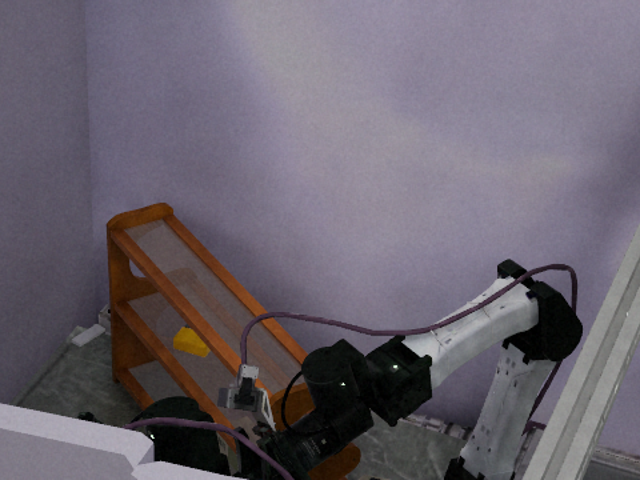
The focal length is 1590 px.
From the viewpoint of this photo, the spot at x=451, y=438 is 2.45 meters away.
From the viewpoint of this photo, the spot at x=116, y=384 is 2.51 meters away.
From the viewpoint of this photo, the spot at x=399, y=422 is 2.47 meters away.
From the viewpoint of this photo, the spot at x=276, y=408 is 2.03 meters away.
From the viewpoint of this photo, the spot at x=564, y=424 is 1.02 meters away.
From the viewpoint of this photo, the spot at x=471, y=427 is 2.52 meters away.
